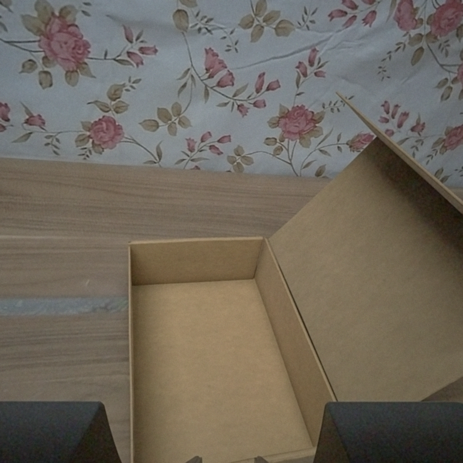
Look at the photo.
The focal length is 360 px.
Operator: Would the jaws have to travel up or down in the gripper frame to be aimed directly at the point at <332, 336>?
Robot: Down.
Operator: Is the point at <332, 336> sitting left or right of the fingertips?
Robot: Right.
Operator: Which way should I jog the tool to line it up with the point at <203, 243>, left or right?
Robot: Left.
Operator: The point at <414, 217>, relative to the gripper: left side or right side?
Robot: Right.
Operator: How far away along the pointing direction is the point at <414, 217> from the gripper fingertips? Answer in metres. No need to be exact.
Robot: 0.15 m.
